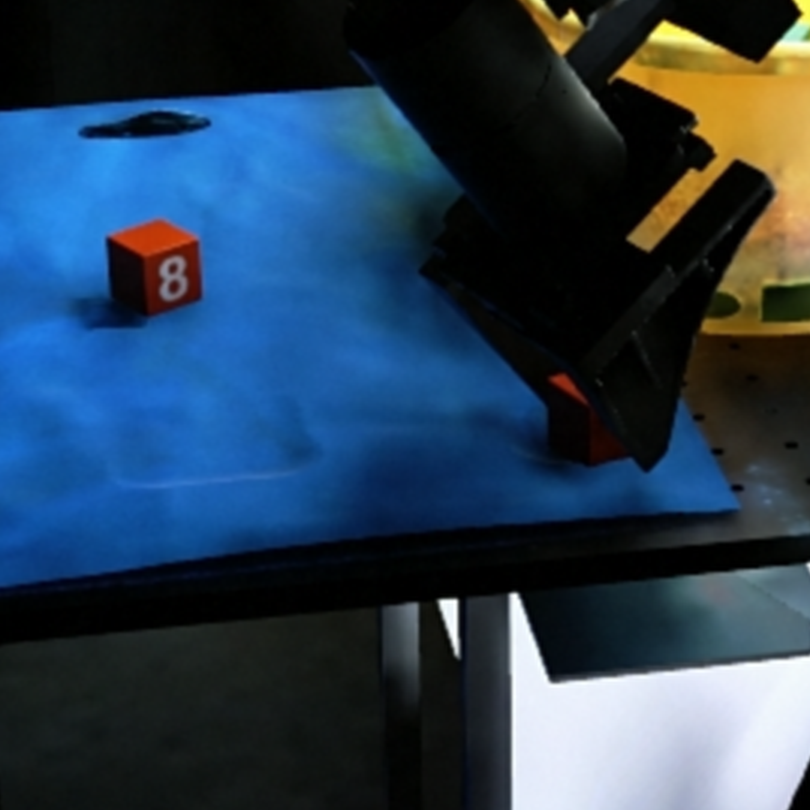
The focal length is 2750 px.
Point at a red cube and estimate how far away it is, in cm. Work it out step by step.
Pixel: (152, 275)
Opposite edges: (108, 272), (201, 265)
Apparent size = √((201 - 108)² + (272 - 265)²) = 93 px
True size ≈ 4.1 cm
Distance = focal length × true size / apparent size = 2750 × 4.1 / 93 = 121.2 cm
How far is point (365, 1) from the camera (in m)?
0.898
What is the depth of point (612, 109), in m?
1.013
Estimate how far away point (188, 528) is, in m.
1.016
